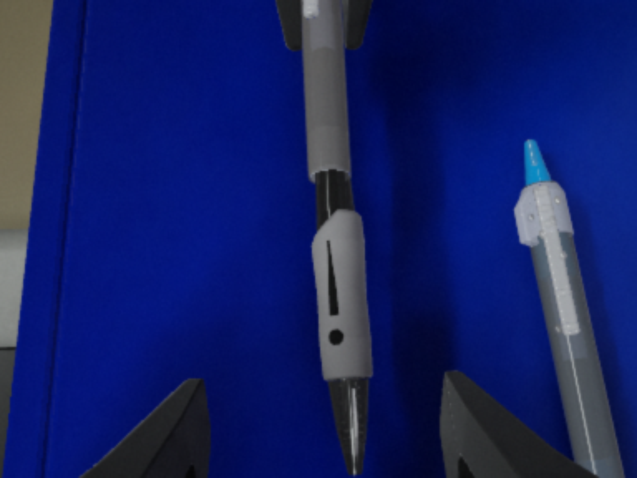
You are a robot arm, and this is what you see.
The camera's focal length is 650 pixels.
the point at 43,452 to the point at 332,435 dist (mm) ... 68
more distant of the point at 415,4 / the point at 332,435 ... point at 415,4
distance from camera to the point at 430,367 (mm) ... 158
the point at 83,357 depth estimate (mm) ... 159
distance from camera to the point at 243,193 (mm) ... 172
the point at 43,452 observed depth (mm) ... 153
